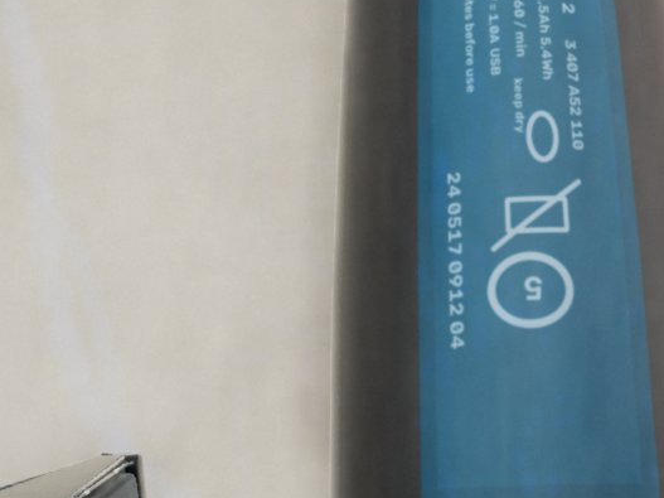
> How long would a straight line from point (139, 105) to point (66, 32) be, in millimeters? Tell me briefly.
Straight line: 14 mm.
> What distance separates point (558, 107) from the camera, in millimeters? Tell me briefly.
Maybe 104 mm.
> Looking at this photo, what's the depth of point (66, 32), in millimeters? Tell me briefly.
It's about 154 mm away.
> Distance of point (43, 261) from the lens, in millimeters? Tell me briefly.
It's about 146 mm away.
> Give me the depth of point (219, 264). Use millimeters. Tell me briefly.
It's 144 mm away.
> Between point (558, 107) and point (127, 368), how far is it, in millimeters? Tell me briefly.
Around 66 mm.
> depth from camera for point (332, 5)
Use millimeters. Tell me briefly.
153 mm, roughly.
